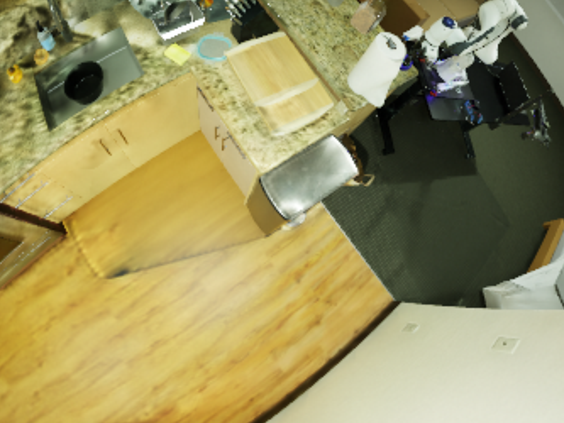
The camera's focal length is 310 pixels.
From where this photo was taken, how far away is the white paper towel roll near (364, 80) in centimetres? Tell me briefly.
Around 113.4 cm.

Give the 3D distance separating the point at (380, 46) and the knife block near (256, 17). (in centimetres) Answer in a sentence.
My estimate is 55.1 cm.

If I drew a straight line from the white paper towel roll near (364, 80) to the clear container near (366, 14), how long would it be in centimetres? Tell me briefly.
Somewhere around 39.5 cm.

